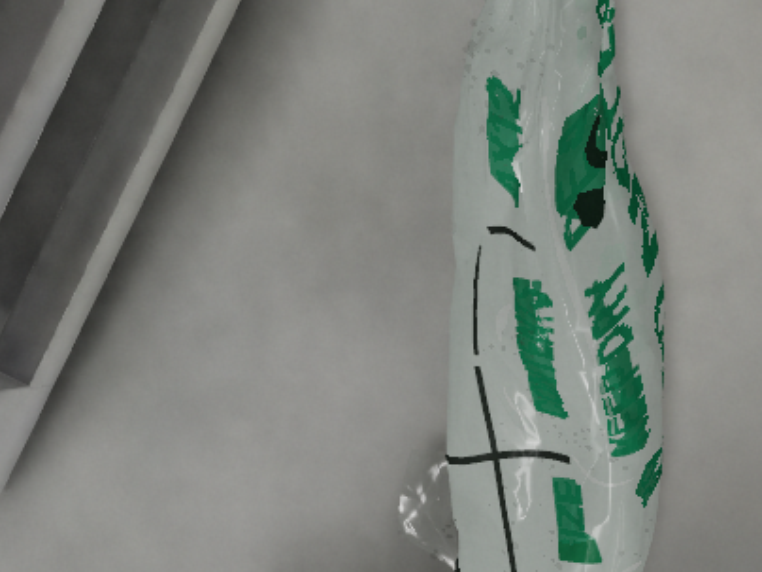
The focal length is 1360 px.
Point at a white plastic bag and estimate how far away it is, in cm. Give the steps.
Position in the image: (532, 486)
Edge pixels: (451, 315), (663, 345)
Span in pixels = sqrt((663 - 451)^2 + (345 - 315)^2) = 214 px
True span ≈ 3.3 cm
Distance = focal length * true span / span in pixels = 1360 * 3.3 / 214 = 21.0 cm
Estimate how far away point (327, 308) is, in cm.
22.7
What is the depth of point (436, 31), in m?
0.226
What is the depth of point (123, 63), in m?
0.219
